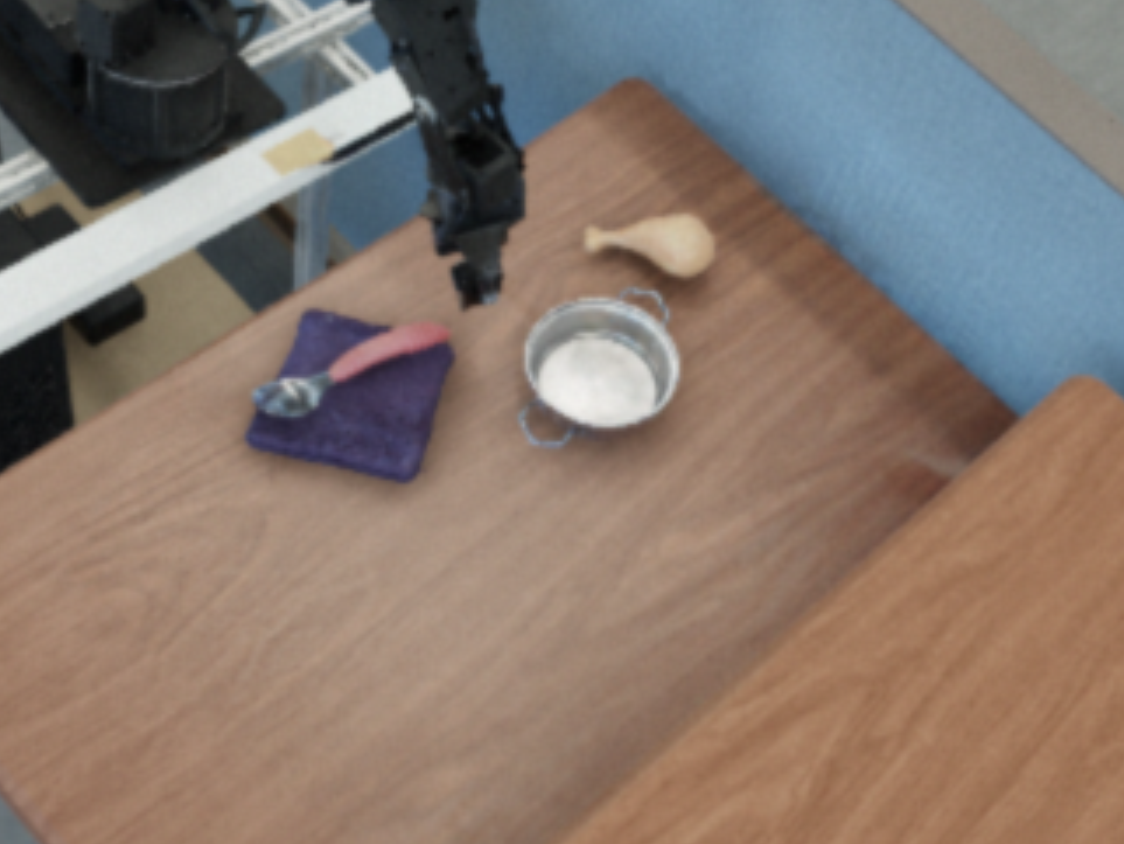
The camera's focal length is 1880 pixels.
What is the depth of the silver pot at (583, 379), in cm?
124.5
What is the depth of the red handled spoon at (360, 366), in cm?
119.1
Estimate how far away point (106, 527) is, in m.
1.084
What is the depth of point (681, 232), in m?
1.266
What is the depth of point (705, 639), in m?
1.123
